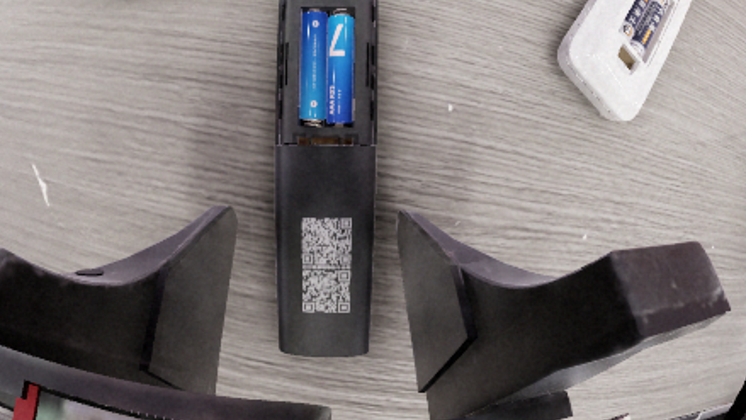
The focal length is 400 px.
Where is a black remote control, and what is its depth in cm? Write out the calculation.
Pixel: (330, 306)
Edge pixels: (275, 174), (375, 175)
Size in the image = √((375 − 275)² + (175 − 174)²) = 100 px
True size ≈ 3.8 cm
Distance = focal length × true size ÷ size in the image = 400 × 3.8 ÷ 100 = 15.2 cm
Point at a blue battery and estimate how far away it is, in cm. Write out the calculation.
Pixel: (315, 21)
Edge pixels: (312, 120), (315, 10)
Size in the image = √((315 − 312)² + (120 − 10)²) = 110 px
True size ≈ 4.3 cm
Distance = focal length × true size ÷ size in the image = 400 × 4.3 ÷ 110 = 15.6 cm
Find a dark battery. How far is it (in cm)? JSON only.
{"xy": [656, 11], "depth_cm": 14.1}
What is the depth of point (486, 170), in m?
0.168
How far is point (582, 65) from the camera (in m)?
0.147
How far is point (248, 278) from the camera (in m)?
0.171
